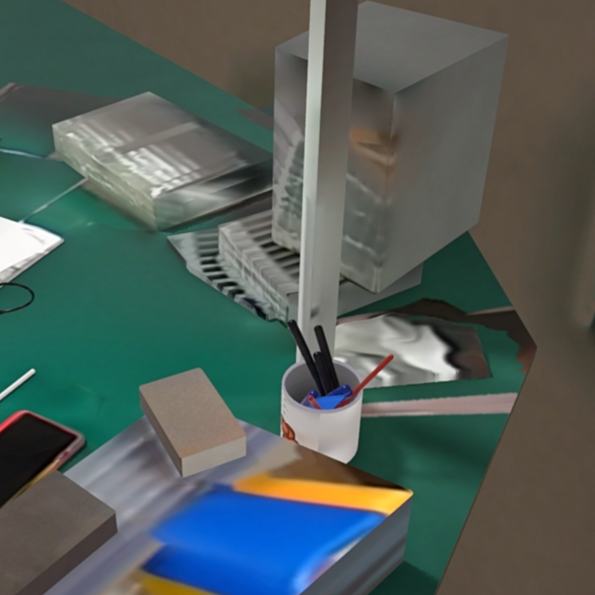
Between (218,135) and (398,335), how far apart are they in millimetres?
475

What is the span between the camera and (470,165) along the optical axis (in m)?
1.15

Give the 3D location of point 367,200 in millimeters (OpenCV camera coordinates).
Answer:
(76, -104, 1048)

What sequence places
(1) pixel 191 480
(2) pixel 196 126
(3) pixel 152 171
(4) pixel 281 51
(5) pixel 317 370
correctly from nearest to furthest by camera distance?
(1) pixel 191 480 → (5) pixel 317 370 → (4) pixel 281 51 → (3) pixel 152 171 → (2) pixel 196 126

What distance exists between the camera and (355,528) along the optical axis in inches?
30.94

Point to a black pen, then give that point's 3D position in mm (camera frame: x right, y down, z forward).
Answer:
[333,375], at (35, 77, 961)

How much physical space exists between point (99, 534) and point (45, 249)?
570 millimetres

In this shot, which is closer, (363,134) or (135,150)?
(363,134)

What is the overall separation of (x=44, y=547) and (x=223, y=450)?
0.17 metres

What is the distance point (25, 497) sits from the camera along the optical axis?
0.77 meters

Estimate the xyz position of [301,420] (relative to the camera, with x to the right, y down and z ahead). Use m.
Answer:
(0.004, 0.115, 0.922)

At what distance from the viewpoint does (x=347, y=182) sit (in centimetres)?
105.7

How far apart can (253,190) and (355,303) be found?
0.29 m

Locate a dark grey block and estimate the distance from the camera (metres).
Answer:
[44, 556], 0.726 metres

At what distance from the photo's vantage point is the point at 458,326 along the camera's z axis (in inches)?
44.11

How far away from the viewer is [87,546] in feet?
2.46

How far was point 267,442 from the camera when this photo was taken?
2.820 feet

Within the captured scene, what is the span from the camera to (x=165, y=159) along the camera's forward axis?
134.9 cm

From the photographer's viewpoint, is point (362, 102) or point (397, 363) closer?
point (362, 102)

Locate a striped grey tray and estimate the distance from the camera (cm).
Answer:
(200, 249), 124.0 cm
